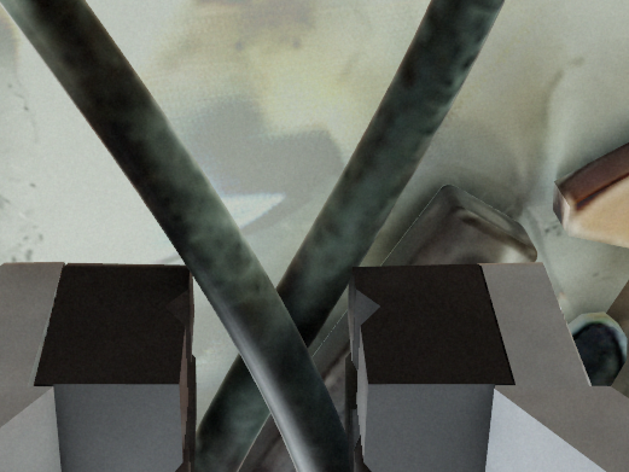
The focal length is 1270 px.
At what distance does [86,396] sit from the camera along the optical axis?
0.08 metres

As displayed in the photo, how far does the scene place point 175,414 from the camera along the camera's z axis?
8.3 centimetres

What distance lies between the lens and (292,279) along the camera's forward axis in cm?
9.7

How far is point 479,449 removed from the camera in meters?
0.09

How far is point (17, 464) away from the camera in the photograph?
0.262 feet

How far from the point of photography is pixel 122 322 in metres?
0.09

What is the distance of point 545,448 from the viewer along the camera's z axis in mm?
79

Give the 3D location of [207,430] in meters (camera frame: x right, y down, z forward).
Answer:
(-0.009, 0.016, 0.104)

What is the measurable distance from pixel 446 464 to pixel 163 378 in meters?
0.02

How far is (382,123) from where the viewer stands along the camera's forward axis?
3.56 inches

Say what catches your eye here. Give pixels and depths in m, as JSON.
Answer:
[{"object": "thin dark curved rod", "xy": [344, 232], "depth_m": 0.094}]

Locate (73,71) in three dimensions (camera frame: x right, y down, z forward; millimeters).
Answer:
(-16, -11, 82)

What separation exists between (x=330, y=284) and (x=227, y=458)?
18mm
